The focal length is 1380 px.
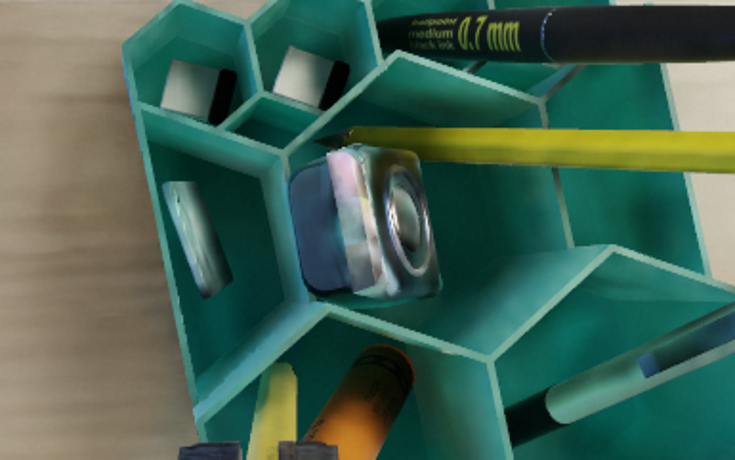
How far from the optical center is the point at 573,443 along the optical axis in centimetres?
32.9

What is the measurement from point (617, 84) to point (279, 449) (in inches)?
6.55

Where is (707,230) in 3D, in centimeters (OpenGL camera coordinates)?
(8.2, 0.0, -33.8)

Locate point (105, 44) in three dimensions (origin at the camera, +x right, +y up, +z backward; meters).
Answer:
(-0.061, 0.043, -0.319)

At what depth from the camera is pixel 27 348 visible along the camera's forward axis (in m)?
0.314

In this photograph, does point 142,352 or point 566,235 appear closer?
point 566,235

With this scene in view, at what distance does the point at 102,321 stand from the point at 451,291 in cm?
8.2

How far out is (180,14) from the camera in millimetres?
292

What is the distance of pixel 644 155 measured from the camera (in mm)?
241

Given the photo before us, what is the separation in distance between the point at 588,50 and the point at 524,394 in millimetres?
104

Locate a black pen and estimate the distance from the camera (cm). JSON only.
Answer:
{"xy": [665, 39], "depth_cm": 23.6}

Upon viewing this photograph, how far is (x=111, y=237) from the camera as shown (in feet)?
1.042

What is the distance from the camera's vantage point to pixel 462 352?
240 mm

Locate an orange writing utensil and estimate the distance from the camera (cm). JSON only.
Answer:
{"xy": [378, 401], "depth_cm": 28.8}

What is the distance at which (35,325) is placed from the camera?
0.314 meters

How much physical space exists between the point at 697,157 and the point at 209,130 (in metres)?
0.090

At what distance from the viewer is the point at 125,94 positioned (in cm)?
31.9
